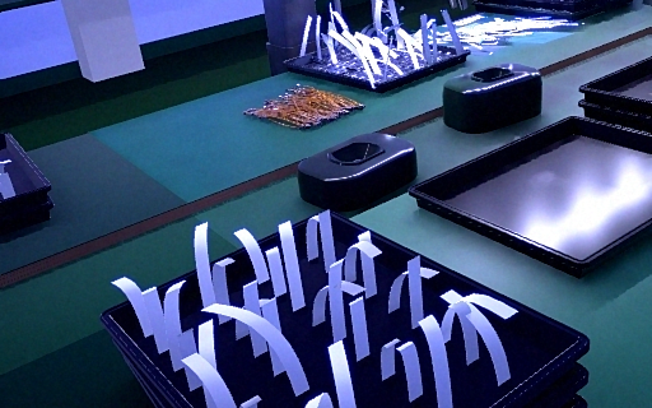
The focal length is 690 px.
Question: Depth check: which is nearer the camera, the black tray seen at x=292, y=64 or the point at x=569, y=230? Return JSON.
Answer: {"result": "point at x=569, y=230"}

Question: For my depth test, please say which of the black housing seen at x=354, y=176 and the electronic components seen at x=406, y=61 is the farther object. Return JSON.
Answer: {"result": "electronic components"}

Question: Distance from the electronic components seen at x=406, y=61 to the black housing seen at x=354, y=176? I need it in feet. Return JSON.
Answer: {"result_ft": 2.5}

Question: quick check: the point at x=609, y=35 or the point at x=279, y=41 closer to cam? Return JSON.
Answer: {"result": "point at x=609, y=35"}

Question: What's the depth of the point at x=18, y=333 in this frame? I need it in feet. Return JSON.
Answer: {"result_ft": 3.2}

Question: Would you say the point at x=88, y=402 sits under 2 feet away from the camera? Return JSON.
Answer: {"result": false}

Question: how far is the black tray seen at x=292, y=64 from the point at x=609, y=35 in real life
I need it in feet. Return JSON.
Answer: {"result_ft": 2.9}

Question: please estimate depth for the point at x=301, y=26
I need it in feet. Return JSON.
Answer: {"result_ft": 7.9}

